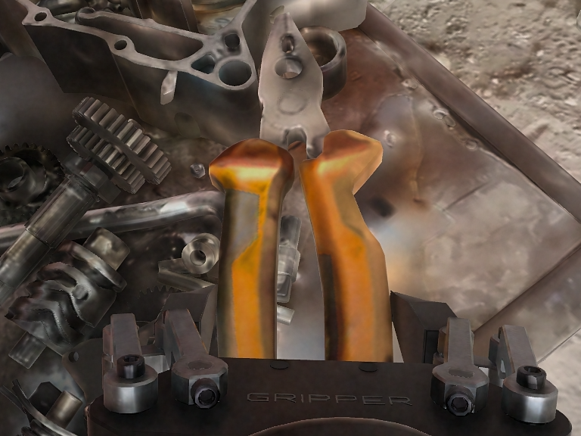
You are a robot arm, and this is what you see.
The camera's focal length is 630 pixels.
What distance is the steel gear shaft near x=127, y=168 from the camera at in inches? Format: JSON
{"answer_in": 13.5}
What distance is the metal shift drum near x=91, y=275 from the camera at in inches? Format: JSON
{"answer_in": 12.7}
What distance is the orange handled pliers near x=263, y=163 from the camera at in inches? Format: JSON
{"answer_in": 10.0}
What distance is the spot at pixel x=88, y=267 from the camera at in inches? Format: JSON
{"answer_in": 12.7}
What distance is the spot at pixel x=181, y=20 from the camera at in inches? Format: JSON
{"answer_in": 15.4}
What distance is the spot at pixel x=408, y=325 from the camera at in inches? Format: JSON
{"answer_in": 7.8}
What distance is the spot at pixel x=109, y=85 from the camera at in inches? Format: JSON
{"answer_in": 15.7}
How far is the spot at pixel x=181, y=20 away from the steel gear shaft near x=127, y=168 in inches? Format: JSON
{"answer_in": 4.2}
